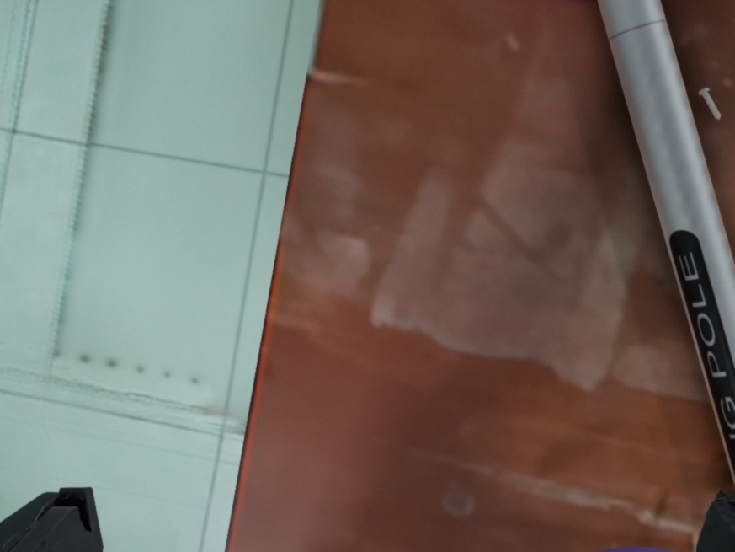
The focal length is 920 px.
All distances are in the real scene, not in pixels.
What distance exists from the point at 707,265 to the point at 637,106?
0.06 metres

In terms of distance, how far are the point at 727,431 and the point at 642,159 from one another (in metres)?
0.09

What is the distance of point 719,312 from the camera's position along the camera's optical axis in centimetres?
29.8

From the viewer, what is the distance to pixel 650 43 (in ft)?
0.96

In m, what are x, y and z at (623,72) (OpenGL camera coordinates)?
(0.083, 0.066, -0.300)

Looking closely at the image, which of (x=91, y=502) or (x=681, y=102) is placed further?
(x=681, y=102)

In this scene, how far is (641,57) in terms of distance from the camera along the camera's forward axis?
0.29 meters

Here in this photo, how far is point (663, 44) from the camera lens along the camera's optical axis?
11.58 inches

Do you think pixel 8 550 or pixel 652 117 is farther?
pixel 652 117

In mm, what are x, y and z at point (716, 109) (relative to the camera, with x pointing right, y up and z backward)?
(118, 56, -314)

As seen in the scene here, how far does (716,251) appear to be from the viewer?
0.30m

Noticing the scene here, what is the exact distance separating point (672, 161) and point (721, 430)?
0.09 m

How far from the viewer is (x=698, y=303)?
301 mm

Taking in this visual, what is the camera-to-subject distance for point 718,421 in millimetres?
309

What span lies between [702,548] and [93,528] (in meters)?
0.06

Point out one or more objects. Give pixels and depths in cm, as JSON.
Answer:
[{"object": "silver trekking pole", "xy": [659, 86], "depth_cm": 29.4}]

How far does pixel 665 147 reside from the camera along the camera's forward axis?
296 mm
